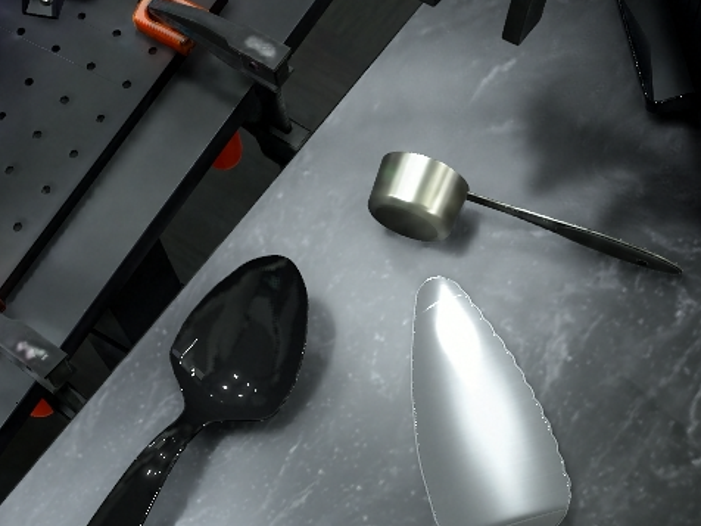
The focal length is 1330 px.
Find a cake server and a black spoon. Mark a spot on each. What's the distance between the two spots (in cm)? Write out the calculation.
Cake server: pixel (498, 482), depth ~ 55.7 cm
Black spoon: pixel (268, 310), depth ~ 58.9 cm
Gap in the image plane ~ 12.0 cm
Depth gap = 58.9 - 55.7 = 3.2 cm
Straight-line distance = sqrt(gap in the image plane**2 + depth gap**2) = sqrt(12.0**2 + 3.2**2) = 12.4 cm
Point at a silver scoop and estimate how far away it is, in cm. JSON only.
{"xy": [423, 207], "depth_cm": 58.2}
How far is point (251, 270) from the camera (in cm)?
58.3
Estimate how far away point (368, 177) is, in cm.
63.3
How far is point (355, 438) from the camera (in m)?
0.580
